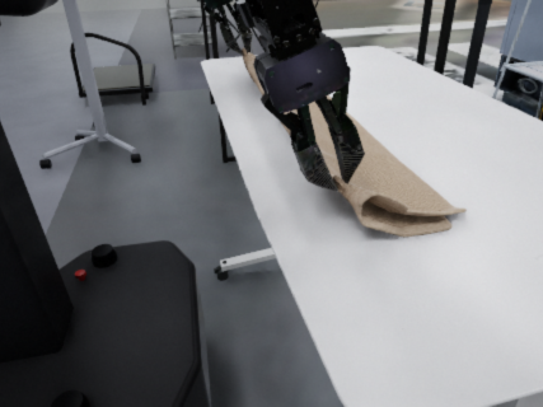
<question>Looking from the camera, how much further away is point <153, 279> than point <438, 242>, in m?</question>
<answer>0.644 m</answer>
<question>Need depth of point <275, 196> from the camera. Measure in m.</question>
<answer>0.597 m</answer>
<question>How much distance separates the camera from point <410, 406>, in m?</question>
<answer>0.324 m</answer>
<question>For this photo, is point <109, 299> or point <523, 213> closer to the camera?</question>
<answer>Point <523, 213></answer>
